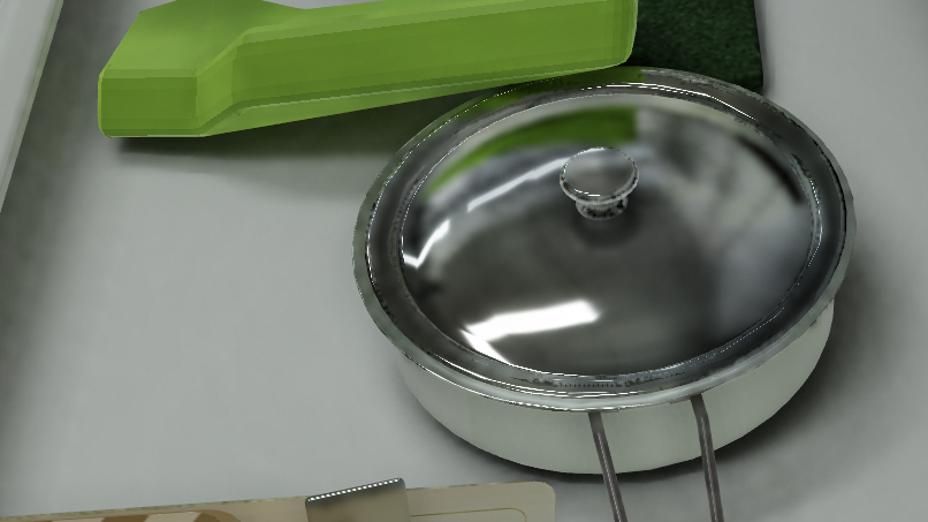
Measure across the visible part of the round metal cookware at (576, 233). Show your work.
Physical size ≈ 9.6 cm
Edge pixels: (366, 233), (845, 233)
Size in pixels = 845 - 366 = 479 px
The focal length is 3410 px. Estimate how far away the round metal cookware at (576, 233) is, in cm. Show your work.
Depth = focal length * physical size / size in pixels = 3410 * 9.6 / 479 = 68.3 cm
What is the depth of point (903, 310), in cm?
69.5
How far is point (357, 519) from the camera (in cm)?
60.2
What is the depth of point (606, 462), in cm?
62.9
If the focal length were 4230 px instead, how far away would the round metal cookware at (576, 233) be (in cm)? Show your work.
Depth = focal length * physical size / size in pixels = 4230 * 9.6 / 479 = 84.8 cm
